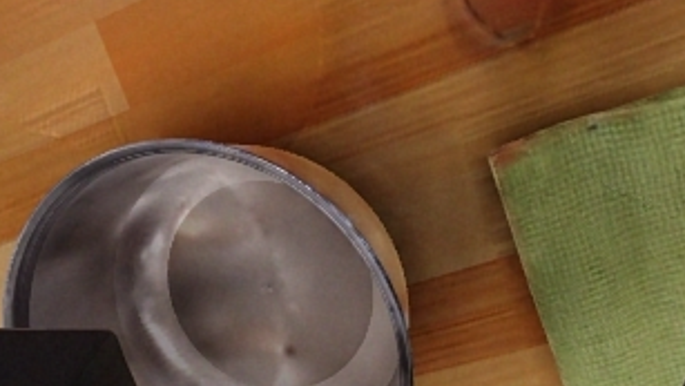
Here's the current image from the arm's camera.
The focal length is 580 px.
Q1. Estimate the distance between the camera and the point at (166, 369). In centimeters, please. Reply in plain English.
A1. The photo places the point at (166, 369) at a depth of 21.9 centimeters.

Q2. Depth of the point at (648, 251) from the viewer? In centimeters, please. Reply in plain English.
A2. As far as I can tell, the point at (648, 251) is 15.7 centimeters from the camera.

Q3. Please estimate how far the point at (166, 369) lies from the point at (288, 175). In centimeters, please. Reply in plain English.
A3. The distance of the point at (166, 369) from the point at (288, 175) is about 11.1 centimeters.

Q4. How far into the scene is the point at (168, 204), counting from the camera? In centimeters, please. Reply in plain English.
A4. The estimated depth of the point at (168, 204) from the camera is 20.7 centimeters.

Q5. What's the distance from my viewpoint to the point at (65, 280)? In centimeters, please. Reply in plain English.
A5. The point at (65, 280) is at a depth of 19.2 centimeters.

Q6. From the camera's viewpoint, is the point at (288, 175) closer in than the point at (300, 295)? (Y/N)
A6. Y

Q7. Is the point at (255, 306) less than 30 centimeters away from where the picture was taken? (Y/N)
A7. Y

